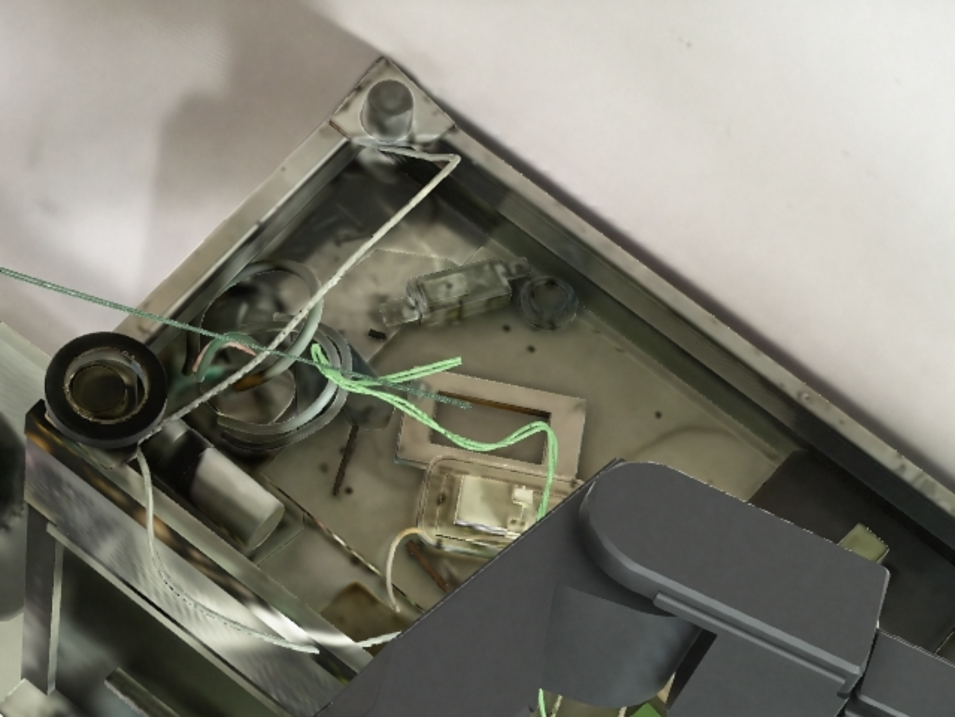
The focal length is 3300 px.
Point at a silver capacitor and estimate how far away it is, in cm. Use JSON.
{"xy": [196, 466], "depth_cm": 203.1}
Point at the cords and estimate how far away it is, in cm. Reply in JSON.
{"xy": [348, 265], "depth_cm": 197.0}
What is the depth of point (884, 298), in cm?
197.7
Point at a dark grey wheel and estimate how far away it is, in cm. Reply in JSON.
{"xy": [543, 306], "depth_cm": 214.1}
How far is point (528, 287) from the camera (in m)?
2.15
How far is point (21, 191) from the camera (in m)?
2.66
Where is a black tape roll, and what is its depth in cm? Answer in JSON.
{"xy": [136, 427], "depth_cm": 196.1}
